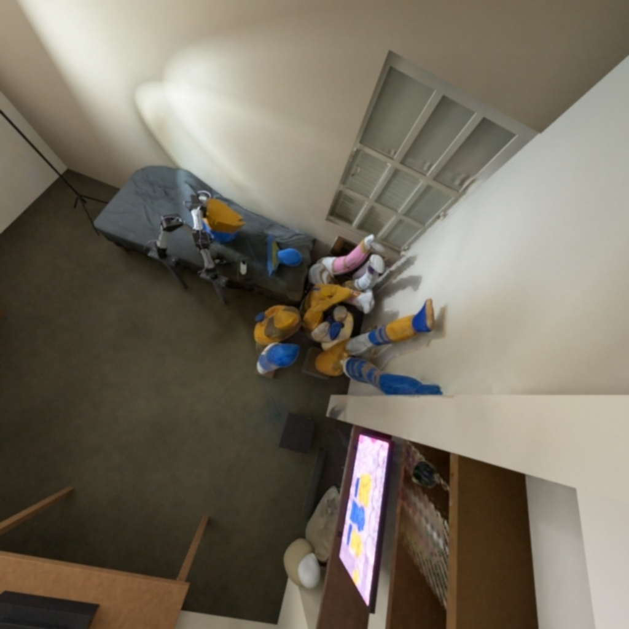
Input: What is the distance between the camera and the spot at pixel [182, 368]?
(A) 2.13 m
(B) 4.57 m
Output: (A)
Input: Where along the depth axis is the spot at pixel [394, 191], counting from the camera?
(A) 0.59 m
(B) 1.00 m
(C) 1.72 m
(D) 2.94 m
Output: (C)
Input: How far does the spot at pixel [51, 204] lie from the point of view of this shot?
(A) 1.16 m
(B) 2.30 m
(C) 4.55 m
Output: (B)
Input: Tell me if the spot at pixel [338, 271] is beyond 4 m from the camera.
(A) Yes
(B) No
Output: (B)
